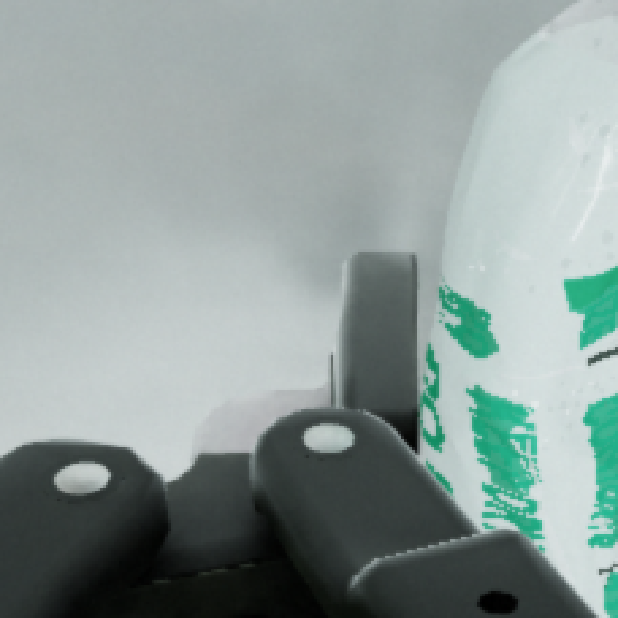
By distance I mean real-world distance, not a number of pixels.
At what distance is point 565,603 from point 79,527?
36 mm

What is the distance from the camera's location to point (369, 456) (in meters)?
0.118

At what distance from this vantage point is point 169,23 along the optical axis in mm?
156

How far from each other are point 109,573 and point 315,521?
0.015 meters

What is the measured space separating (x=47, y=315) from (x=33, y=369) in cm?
1.1

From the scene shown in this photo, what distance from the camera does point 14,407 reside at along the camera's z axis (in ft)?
0.668

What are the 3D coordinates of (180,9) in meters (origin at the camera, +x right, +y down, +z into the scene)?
(-0.012, -0.029, 0.155)

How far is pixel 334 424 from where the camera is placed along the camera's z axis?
12.2 centimetres

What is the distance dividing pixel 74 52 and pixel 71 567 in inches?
2.69

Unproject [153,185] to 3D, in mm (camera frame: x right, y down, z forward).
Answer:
(-17, -13, 173)

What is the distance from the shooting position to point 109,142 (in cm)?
16.8

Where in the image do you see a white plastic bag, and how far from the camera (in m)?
(600, 204), 0.144 m

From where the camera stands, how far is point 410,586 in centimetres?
9.5

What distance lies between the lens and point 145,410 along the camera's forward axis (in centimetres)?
20.3

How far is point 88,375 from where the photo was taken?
0.650ft
